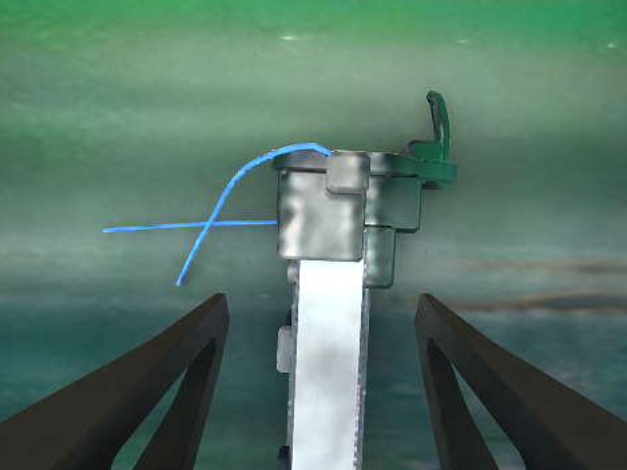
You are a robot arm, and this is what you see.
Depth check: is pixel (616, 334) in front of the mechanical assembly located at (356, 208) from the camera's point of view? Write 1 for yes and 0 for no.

0

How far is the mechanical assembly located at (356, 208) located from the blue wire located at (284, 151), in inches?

Roughly 1.3 inches.

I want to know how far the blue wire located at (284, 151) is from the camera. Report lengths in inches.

Roughly 4.6 inches.

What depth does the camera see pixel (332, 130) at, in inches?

Roughly 6.9 inches.

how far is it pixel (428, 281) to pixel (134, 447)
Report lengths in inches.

Roughly 7.5 inches.

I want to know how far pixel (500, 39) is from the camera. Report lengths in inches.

Roughly 6.7 inches.

